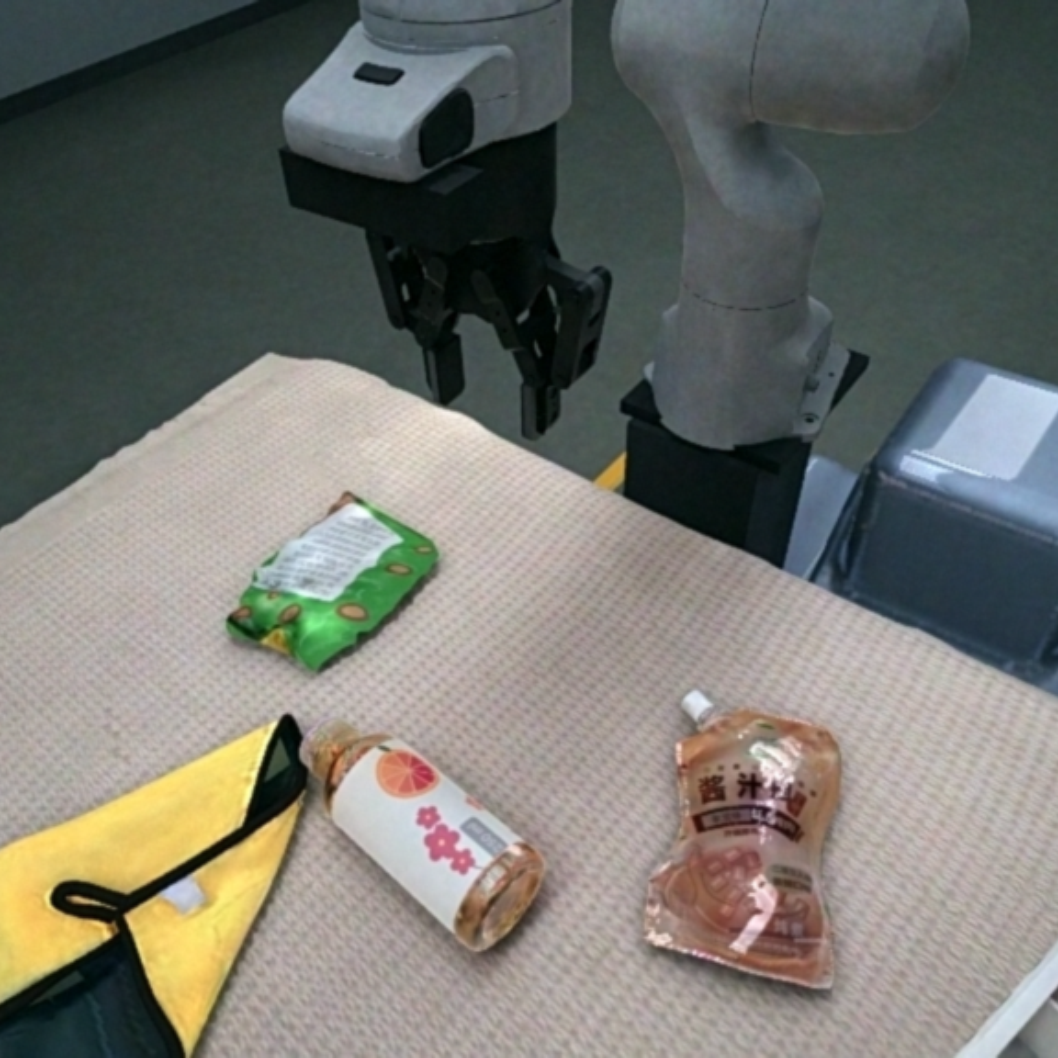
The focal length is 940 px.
> need width of the green snack packet at (313,574)
6.1 inches
> What depth would a depth sensor at the camera report for the brown pouch at (719,904)?
22.3 inches
> From where this photo was taken, how far away is the green snack packet at (313,574)?
29.8 inches
